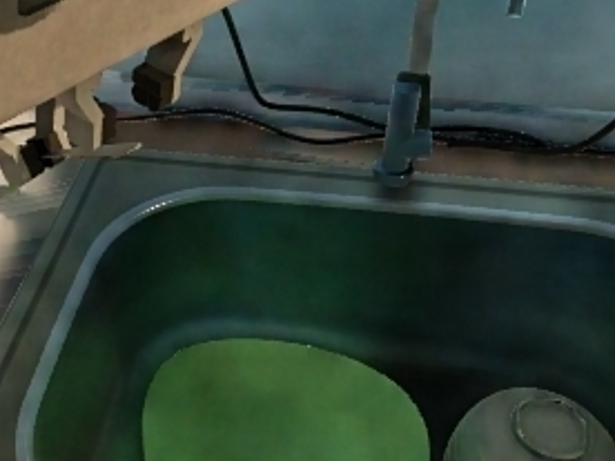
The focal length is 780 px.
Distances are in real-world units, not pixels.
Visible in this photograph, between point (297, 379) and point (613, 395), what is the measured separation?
0.873ft

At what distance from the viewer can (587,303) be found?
704 mm

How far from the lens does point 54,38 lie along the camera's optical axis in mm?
250

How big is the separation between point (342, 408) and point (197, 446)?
0.429ft

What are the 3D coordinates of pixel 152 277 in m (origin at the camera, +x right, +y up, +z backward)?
(-0.137, -0.040, -0.673)

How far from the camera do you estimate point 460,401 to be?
0.744 meters

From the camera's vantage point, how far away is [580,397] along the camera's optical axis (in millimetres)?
743

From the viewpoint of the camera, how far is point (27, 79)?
24.9 centimetres

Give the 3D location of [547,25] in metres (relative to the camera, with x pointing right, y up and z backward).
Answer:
(0.203, 0.179, -0.696)

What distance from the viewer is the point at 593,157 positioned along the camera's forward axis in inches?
29.38

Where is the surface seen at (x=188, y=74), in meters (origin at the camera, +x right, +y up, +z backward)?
(-0.118, 0.154, -0.747)

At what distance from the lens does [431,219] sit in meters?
0.672

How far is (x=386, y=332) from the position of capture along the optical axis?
74.3cm

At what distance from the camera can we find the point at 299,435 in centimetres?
67.9
